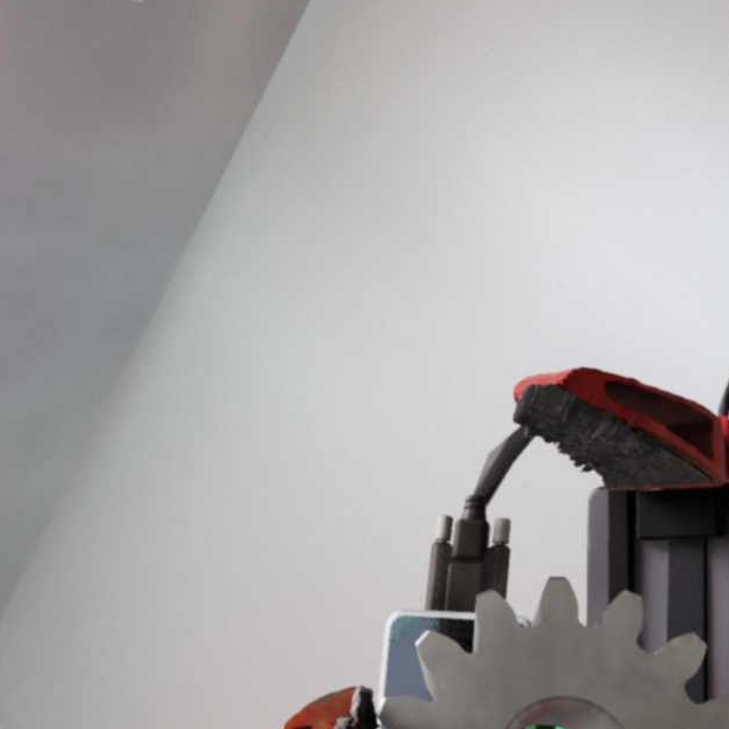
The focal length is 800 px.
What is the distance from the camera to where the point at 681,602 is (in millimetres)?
175

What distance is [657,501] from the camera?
0.185 metres

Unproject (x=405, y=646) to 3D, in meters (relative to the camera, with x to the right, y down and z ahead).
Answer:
(0.011, 0.076, 0.210)

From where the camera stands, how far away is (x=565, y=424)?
0.136 meters

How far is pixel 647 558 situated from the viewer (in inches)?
7.30

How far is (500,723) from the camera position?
0.268 feet

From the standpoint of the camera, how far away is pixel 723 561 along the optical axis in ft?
0.570

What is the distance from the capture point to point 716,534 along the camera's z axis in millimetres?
173

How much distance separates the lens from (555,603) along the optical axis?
88 millimetres

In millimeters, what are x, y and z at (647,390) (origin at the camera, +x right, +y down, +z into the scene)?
(52, 5, 141)

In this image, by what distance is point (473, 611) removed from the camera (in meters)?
0.221
